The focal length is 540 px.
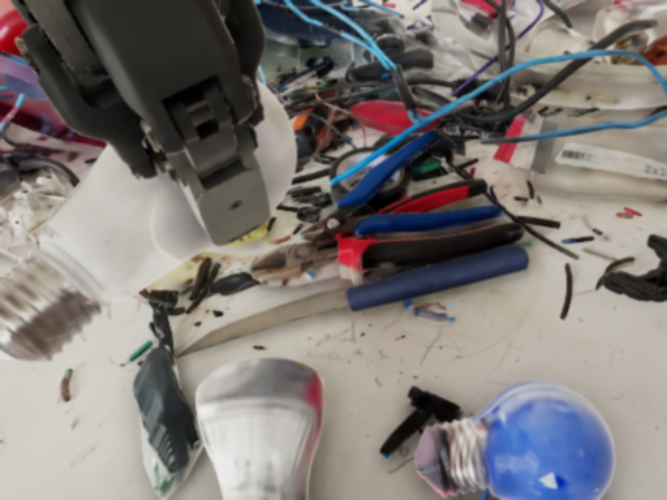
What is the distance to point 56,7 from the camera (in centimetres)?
9.6

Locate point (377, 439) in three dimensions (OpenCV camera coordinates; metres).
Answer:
(0.019, 0.083, 0.236)

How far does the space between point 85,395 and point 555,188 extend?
0.30m

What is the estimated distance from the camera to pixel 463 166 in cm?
37.8

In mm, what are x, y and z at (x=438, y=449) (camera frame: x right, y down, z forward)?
(39, 75, 203)

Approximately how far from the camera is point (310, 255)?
31.1cm

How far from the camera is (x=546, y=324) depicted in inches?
10.68

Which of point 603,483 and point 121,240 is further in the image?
point 603,483

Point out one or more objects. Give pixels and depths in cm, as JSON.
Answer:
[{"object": "reflector light bulb", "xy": [237, 402], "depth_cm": 20.1}, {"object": "blue light bulb", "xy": [545, 435], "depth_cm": 18.5}, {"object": "black tape scraps", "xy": [454, 412], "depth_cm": 23.4}, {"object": "blue handled snips", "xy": [352, 207], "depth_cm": 32.5}, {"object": "knife", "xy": [409, 287], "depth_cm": 29.0}]

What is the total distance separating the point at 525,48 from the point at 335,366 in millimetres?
327

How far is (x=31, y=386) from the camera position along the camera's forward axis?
28.2 cm

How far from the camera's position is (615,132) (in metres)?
0.37

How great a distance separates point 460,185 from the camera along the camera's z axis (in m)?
0.34

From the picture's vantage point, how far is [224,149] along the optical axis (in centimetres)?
12.2

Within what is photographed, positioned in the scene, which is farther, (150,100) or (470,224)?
(470,224)

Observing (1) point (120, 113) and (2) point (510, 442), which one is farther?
(2) point (510, 442)

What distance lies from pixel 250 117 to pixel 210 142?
0.087ft

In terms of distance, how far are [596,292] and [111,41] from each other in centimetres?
26.5
